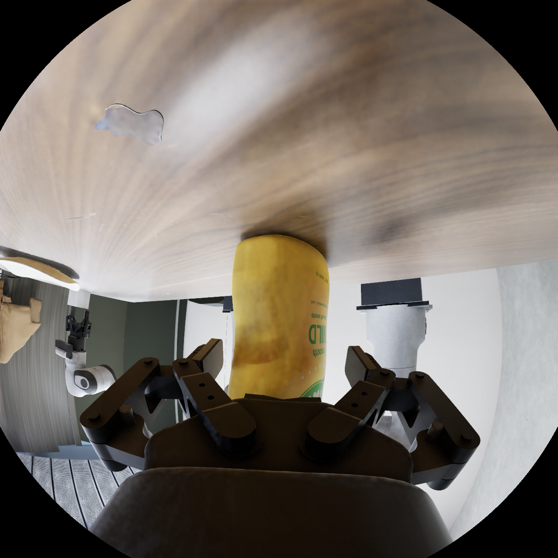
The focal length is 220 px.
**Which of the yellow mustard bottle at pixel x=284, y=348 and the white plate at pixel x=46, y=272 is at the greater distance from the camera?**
the white plate

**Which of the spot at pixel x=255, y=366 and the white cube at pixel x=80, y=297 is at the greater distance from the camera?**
the white cube at pixel x=80, y=297

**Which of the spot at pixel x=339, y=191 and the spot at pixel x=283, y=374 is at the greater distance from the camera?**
the spot at pixel x=283, y=374

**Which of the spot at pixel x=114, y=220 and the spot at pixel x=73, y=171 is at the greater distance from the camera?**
the spot at pixel x=114, y=220

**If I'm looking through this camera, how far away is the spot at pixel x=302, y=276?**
0.13 meters

